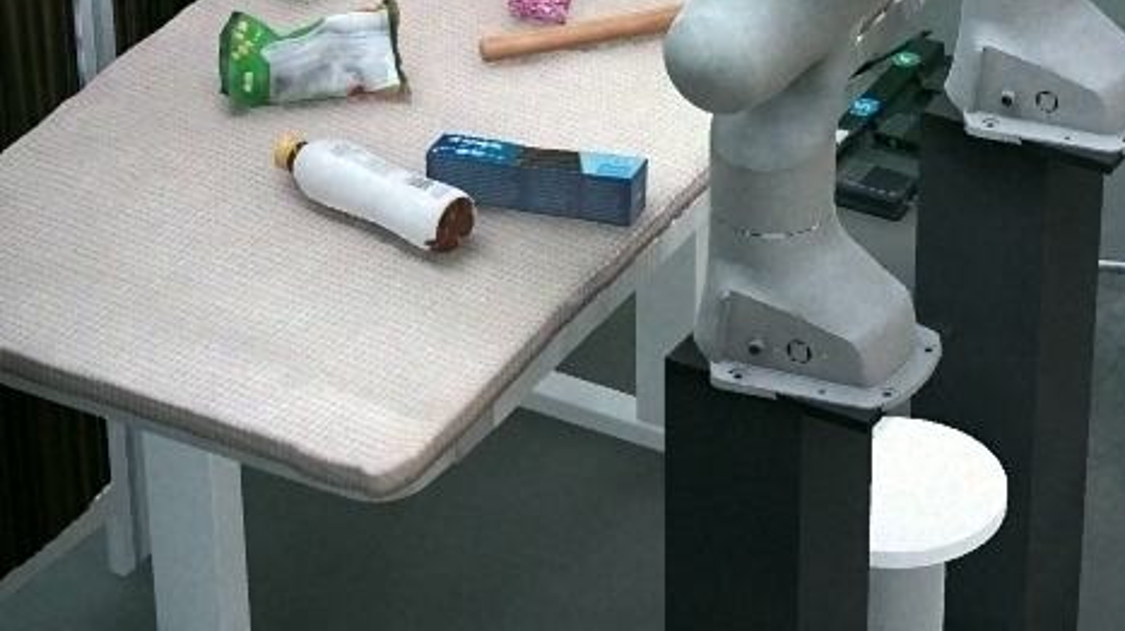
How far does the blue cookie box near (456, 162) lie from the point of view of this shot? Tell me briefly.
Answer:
Maybe 387 centimeters.
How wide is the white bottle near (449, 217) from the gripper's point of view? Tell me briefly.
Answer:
6 centimeters or so.
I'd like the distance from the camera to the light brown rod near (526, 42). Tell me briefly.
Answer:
412 centimeters or so.
